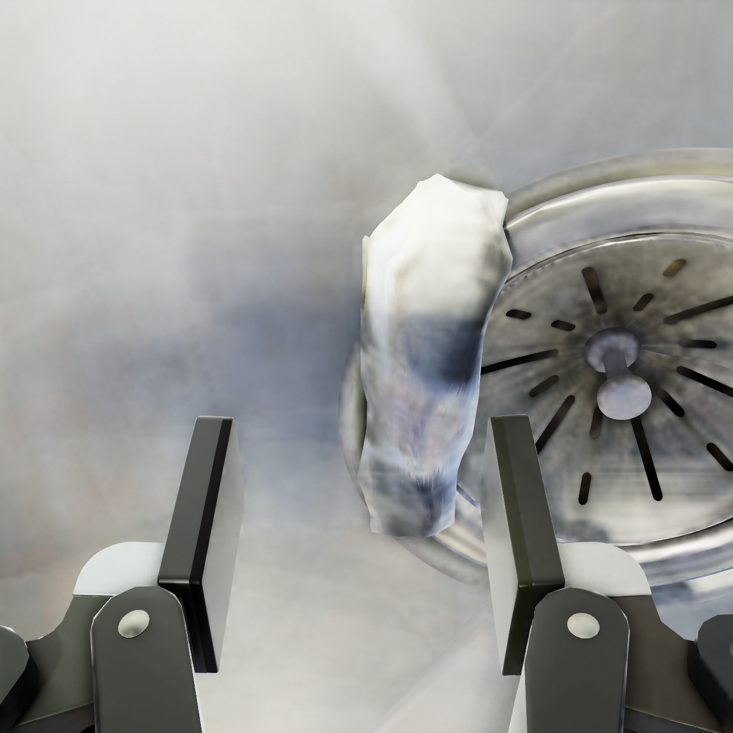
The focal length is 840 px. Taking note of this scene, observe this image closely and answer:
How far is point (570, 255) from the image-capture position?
0.529 feet

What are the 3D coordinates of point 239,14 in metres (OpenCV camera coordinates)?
(-0.020, -0.055, 0.131)

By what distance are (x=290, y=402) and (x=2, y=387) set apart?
0.203 ft

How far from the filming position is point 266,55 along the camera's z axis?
0.442ft

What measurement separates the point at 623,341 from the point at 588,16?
0.087 m

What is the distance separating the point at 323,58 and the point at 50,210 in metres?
0.058

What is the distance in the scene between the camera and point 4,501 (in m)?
0.203

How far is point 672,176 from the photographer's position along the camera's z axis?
0.483 ft

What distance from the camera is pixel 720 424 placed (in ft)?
0.653

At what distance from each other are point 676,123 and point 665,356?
0.074 m

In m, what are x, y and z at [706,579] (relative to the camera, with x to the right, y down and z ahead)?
(0.085, 0.053, 0.211)

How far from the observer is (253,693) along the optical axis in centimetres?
24.8

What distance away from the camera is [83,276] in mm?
163

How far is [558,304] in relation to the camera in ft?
0.599

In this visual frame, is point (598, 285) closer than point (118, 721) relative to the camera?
No

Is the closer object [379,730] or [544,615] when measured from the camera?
[544,615]

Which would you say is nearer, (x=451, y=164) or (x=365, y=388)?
(x=451, y=164)
